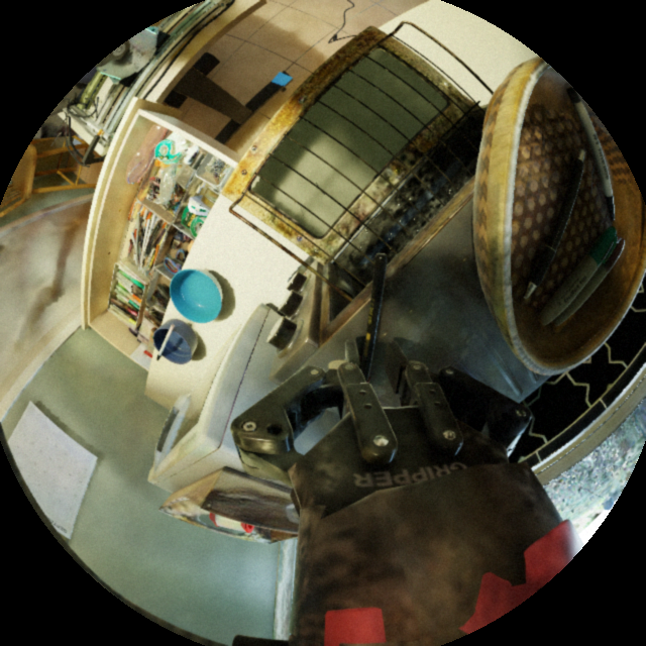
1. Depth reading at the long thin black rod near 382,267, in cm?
14 centimeters
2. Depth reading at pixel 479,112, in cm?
17 centimeters
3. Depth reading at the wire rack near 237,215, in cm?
23 centimeters
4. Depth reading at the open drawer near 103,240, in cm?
46 centimeters
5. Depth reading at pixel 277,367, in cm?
22 centimeters
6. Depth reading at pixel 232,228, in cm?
37 centimeters
